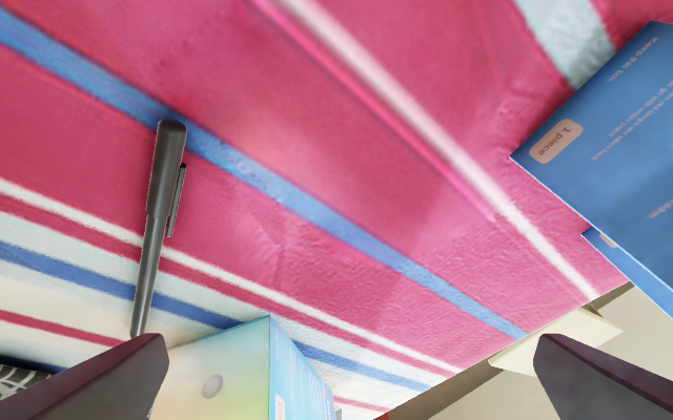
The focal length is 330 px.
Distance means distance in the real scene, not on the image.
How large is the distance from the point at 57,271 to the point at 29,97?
0.267 ft

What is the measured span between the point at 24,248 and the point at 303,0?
0.487 feet

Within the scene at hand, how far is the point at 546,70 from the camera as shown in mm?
128

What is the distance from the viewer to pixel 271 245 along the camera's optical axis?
0.159m

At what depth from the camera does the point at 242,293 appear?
177mm

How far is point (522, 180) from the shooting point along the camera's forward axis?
0.527 ft

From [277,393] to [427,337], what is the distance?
0.395 feet

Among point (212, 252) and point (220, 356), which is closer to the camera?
point (212, 252)

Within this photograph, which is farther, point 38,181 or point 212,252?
point 212,252

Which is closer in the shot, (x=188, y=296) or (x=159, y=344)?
(x=159, y=344)

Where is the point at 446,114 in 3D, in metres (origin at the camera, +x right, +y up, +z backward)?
(0.044, 0.038, -0.133)

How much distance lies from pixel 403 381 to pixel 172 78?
27.3cm

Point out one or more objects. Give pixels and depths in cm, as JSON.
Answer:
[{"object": "dark grey pen", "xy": [160, 208], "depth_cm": 12.7}]

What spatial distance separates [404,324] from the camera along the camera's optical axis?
0.222m

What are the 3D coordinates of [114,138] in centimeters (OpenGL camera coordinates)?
(-7.8, 2.5, -11.7)

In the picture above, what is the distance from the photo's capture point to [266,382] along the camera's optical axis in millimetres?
160

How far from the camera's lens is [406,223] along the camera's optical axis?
16.5cm

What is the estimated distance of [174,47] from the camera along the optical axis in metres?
0.103
